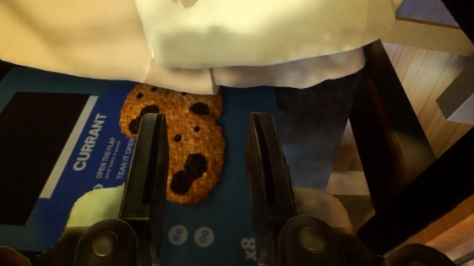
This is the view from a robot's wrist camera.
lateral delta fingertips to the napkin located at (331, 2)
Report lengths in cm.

From here, 5.5 cm to the right.

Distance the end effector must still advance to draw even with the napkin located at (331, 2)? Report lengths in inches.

That'd be 2.5 in.

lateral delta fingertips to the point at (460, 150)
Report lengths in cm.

Around 30.1 cm to the right.

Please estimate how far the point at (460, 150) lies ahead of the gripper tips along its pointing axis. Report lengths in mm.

That'd be 196 mm.

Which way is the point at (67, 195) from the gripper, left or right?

It's left for the point at (67, 195).

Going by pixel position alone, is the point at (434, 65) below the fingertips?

No.

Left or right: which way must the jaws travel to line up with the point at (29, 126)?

Confirmed: left.

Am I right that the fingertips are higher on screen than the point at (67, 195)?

Yes.

